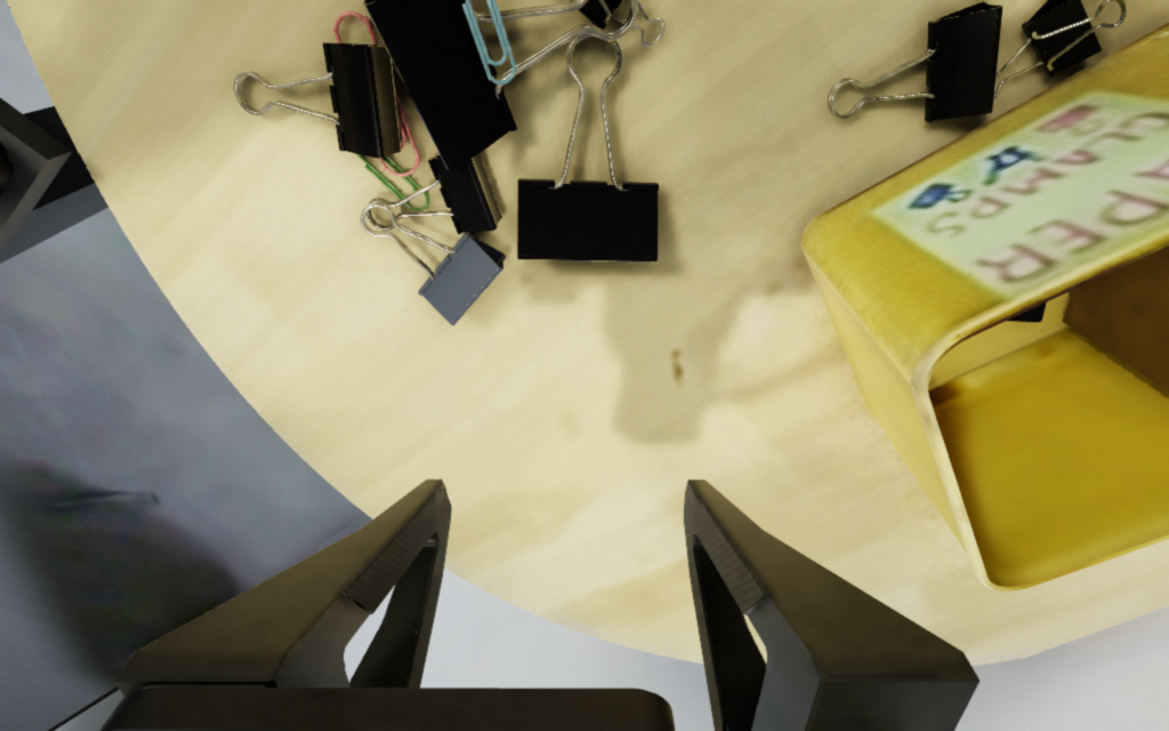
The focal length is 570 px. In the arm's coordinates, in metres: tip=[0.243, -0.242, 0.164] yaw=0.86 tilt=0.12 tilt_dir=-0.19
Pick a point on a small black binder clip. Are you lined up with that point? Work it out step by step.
Small black binder clip: pixel (1057, 22)
Where the gripper would land: (557, 307)
Error right in the picture ≈ 0.165 m
Error up in the picture ≈ 0.104 m
Picture right, in the arm's axes = (cos(yaw), sin(yaw)) = (cos(0.86), sin(0.86)) = (0.652, 0.758)
Picture up, in the arm's axes = (-sin(yaw), cos(yaw)) = (-0.758, 0.652)
Move = error right × picture right + error up × picture up = 0.165 × (0.652, 0.758) + 0.104 × (-0.758, 0.652) = (0.029, 0.193) m
New position = tip + move = (0.243, -0.242) + (0.029, 0.193) = (0.272, -0.049) m
Length of the move = √(0.029² + 0.193²) = 0.195 m
Lined up (within 0.02 m)? 0.195 ≥ 0.02, so no
